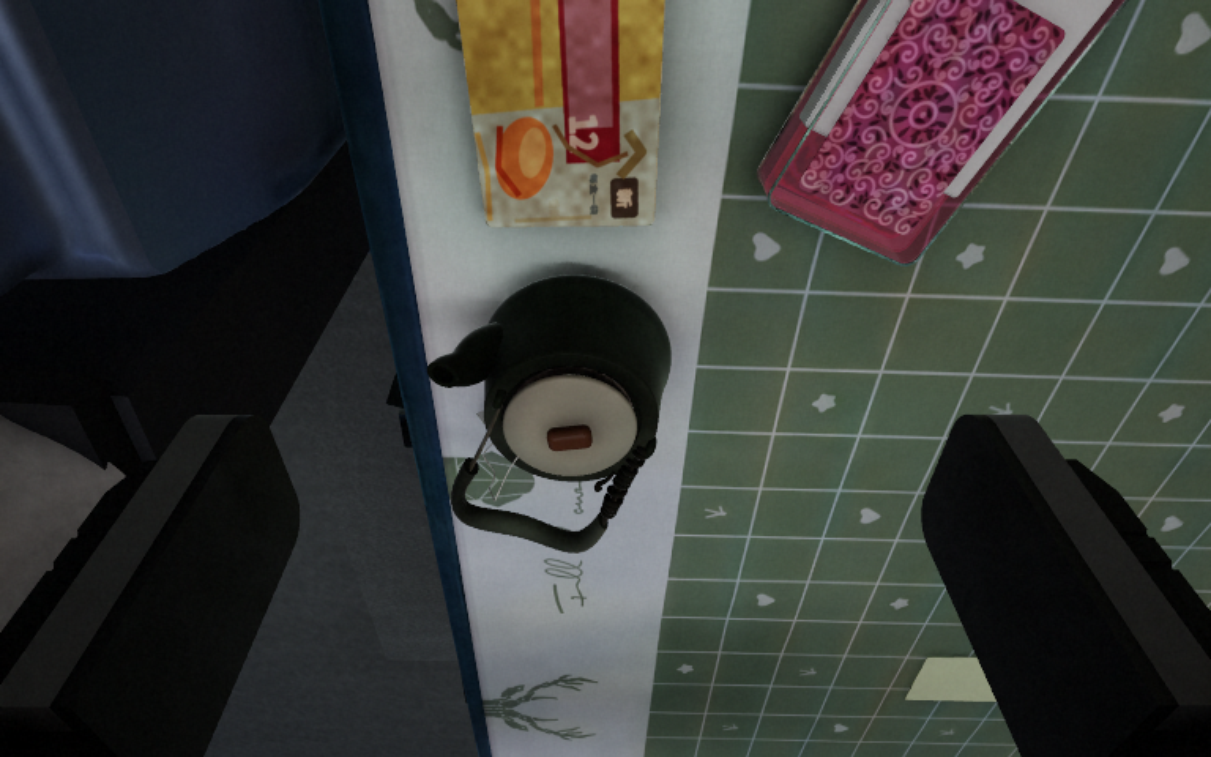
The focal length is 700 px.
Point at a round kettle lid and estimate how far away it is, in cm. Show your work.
Position in the image: (543, 421)
Endpoints: (503, 425), (636, 425)
Apparent span = 636 - 503 = 133 px
Real span: about 5.9 cm
Distance from the camera = focal length * real span / apparent span = 700 * 5.9 / 133 = 31.1 cm
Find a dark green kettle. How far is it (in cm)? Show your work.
Position in the image: (625, 341)
Endpoints: (509, 536), (574, 274)
Apparent span = sqrt((574 - 509)^2 + (536 - 274)^2) = 270 px
Real span: about 13.1 cm
Distance from the camera = focal length * real span / apparent span = 700 * 13.1 / 270 = 34.0 cm
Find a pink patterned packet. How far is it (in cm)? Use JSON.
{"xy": [943, 62], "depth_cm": 25.6}
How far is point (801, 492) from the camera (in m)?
0.442
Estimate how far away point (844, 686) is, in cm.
59.0
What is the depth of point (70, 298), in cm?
46.8
